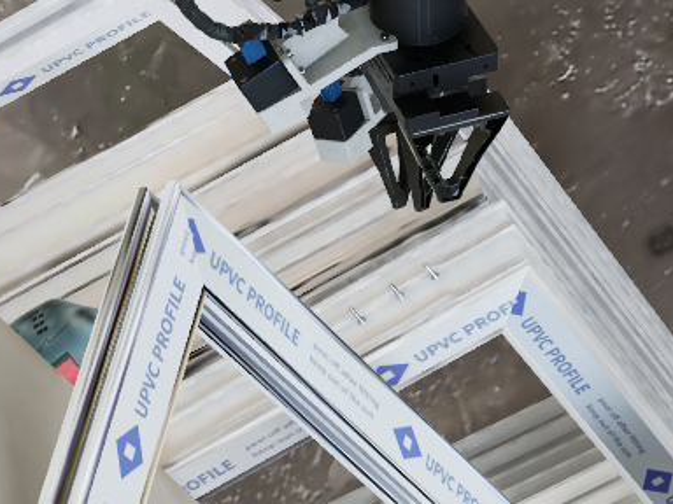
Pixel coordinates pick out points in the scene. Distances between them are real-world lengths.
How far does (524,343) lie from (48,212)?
1.606 feet

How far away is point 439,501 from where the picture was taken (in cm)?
186.1

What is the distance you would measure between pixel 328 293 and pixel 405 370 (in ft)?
0.311

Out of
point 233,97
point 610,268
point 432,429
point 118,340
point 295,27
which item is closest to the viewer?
point 295,27

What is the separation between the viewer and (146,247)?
5.479 ft

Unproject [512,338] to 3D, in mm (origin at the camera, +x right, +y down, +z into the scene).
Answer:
(133, 66, 1934)

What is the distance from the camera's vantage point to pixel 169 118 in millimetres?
2198

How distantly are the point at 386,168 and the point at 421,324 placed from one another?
0.391 feet

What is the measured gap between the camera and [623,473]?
2.070 metres

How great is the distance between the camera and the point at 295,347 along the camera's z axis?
68.79 inches

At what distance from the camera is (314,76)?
146.4 cm

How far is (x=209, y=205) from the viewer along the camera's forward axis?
2105 mm

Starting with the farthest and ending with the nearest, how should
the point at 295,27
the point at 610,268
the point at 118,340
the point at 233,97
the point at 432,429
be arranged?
the point at 610,268, the point at 233,97, the point at 432,429, the point at 118,340, the point at 295,27

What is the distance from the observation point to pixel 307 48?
1.465 meters

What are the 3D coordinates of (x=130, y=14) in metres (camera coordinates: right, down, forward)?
(-0.166, -0.191, 2.052)

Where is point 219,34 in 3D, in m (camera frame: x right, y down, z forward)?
(-0.065, -0.121, 1.419)

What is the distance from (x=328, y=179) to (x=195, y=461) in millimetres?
260

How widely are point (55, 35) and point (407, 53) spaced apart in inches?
25.61

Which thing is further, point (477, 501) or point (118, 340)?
point (477, 501)

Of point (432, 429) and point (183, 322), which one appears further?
point (432, 429)

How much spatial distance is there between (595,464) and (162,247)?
0.942 meters

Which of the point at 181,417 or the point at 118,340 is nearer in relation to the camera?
the point at 118,340

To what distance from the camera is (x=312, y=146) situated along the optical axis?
2.082 meters
